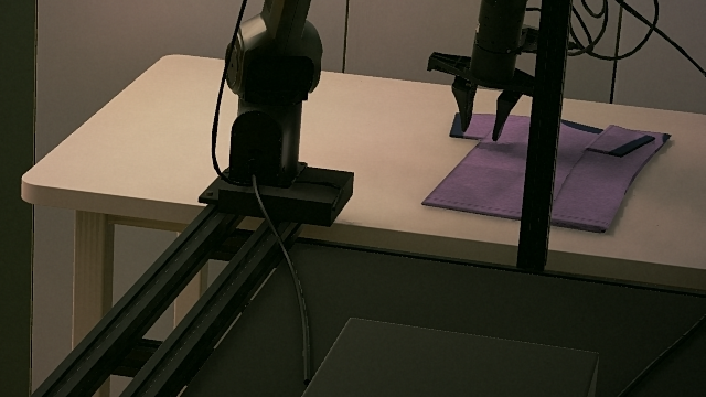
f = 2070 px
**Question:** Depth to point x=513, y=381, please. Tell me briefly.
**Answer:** In camera coordinates, point x=513, y=381 has a depth of 178 centimetres.

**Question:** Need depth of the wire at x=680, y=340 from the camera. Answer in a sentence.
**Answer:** The wire at x=680, y=340 appears at a camera distance of 206 centimetres.

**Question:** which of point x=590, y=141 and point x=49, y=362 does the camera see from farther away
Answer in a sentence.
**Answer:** From the camera's viewpoint, the farther of point x=590, y=141 and point x=49, y=362 is point x=49, y=362.

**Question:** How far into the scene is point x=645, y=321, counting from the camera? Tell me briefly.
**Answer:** Measured from the camera, point x=645, y=321 is 212 centimetres away.

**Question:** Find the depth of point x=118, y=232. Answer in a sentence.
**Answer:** The estimated depth of point x=118, y=232 from the camera is 315 centimetres.

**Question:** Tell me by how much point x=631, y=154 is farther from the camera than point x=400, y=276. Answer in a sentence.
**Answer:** Point x=631, y=154 is farther from the camera than point x=400, y=276 by 48 centimetres.

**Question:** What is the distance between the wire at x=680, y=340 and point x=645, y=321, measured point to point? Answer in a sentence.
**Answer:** In the real scene, the wire at x=680, y=340 and point x=645, y=321 are separated by 7 centimetres, point to point.

